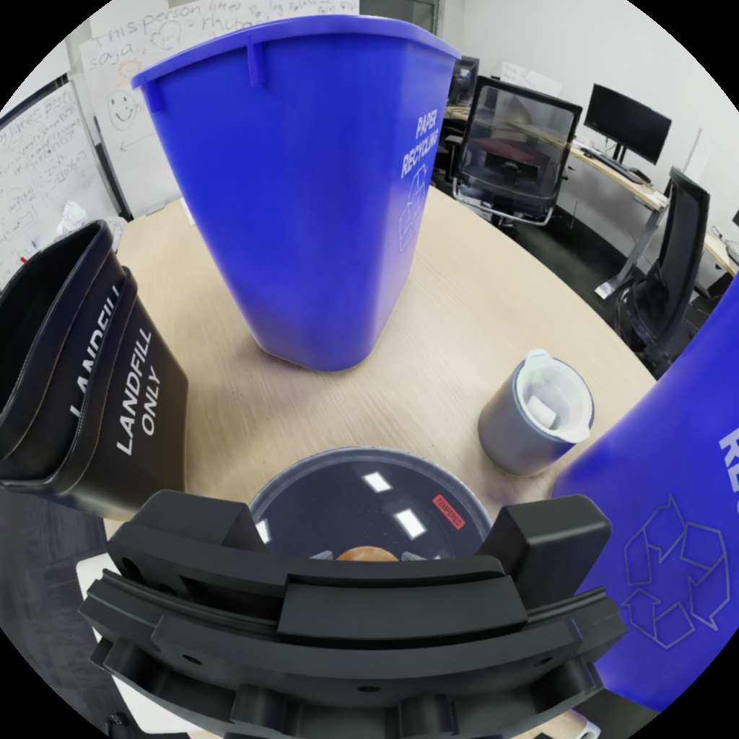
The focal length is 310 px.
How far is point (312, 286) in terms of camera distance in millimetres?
217

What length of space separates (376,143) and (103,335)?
203 mm

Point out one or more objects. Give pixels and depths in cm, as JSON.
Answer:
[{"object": "blue recycling bin", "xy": [289, 142], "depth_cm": 12.3}, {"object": "dark grey cup", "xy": [519, 452], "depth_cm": 23.8}, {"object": "black bin", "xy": [120, 410], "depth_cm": 16.3}, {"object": "white cup insert", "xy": [538, 382], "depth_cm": 26.0}]

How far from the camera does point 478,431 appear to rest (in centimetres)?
29.2

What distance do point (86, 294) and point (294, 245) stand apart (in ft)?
0.468

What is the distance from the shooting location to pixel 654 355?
80.5 centimetres

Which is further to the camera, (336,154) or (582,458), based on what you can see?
(582,458)

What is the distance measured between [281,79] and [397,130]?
0.246ft

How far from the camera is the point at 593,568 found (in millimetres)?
158

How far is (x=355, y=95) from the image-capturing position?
0.107 m

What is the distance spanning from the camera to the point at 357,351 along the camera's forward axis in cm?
30.9

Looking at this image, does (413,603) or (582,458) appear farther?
(582,458)

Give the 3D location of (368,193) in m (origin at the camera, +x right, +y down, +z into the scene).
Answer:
(-0.001, -0.104, 0.164)

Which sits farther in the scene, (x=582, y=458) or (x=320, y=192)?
(x=582, y=458)

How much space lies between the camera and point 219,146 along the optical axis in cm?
13.2

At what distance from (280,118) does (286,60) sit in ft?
0.103

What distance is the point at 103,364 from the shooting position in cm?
14.4

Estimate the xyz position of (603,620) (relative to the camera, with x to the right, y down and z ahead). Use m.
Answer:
(0.033, 0.036, 0.025)
